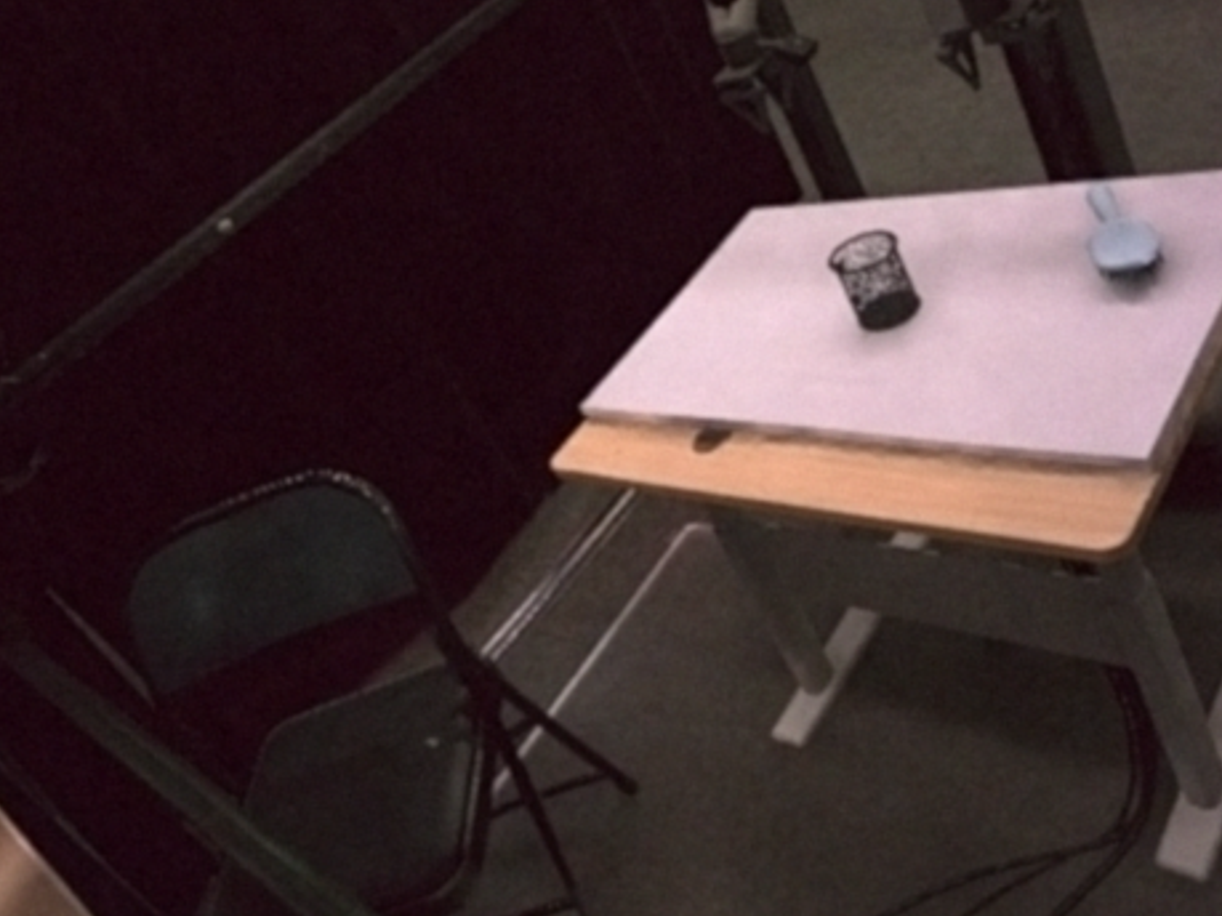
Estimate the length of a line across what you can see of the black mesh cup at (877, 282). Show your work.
Actual size ≈ 13.0 cm
Edge pixels: (854, 236), (899, 326)
Size in pixels = √((899 − 854)² + (326 − 236)²) = 101 px
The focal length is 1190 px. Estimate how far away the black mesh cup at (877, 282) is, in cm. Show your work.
Depth = focal length × actual size / size in pixels = 1190 × 13.0 / 101 = 153.2 cm
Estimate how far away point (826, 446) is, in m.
1.41
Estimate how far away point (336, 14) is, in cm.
235.4
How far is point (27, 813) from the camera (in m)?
1.63
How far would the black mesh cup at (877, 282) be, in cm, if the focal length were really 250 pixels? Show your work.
Depth = focal length × actual size / size in pixels = 250 × 13.0 / 101 = 32.2 cm
